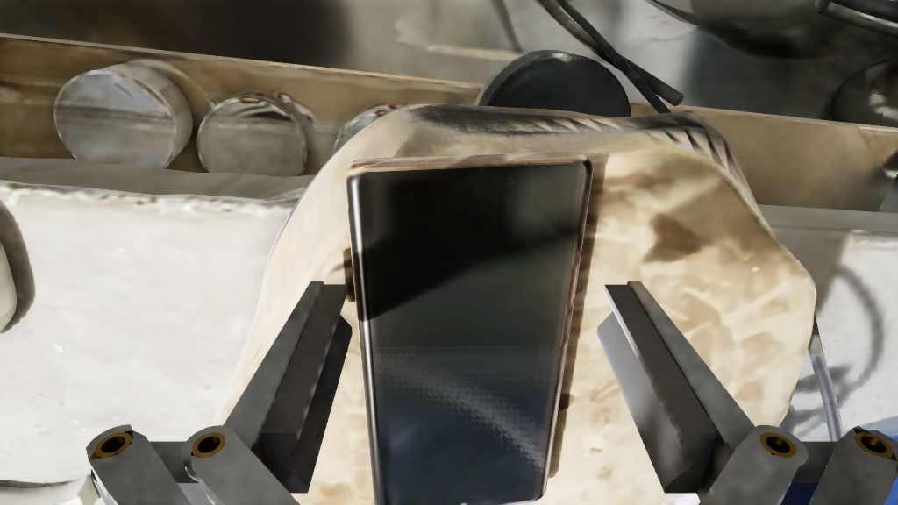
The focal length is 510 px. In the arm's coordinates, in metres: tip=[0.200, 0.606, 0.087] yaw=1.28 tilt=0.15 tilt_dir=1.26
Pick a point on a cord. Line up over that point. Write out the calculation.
Cord: pixel (816, 344)
Where the gripper would land: (471, 278)
Offset right in the picture ≈ 0.181 m
Offset up in the picture ≈ -0.065 m
Picture right, in the arm's axes = (cos(yaw), sin(yaw)) = (cos(1.28), sin(1.28)) = (0.287, 0.958)
Picture up, in the arm's axes = (-sin(yaw), cos(yaw)) = (-0.958, 0.287)
Move = offset right × picture right + offset up × picture up = 0.181 × (0.287, 0.958) + (-0.065) × (-0.958, 0.287) = (0.114, 0.155) m
Target = tip + move = (0.200, 0.606) + (0.114, 0.155) = (0.314, 0.761) m
Distance to move = √(0.114² + 0.155²) = 0.192 m
Lined up to begin with (within 0.02 m)? 0.192 ≥ 0.02, so no
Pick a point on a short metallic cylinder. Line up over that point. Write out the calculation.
Short metallic cylinder: pixel (148, 122)
Where the gripper would land: (471, 278)
Offset right in the picture ≈ -0.182 m
Offset up in the picture ≈ 0.011 m
Picture right, in the arm's axes = (cos(yaw), sin(yaw)) = (cos(1.28), sin(1.28)) = (0.287, 0.958)
Picture up, in the arm's axes = (-sin(yaw), cos(yaw)) = (-0.958, 0.287)
Move = offset right × picture right + offset up × picture up = -0.182 × (0.287, 0.958) + 0.011 × (-0.958, 0.287) = (-0.063, -0.171) m
Target = tip + move = (0.200, 0.606) + (-0.063, -0.171) = (0.137, 0.435) m
Distance to move = √((-0.063)² + (-0.171)²) = 0.182 m
Lined up to begin with (within 0.02 m)? 0.182 ≥ 0.02, so no
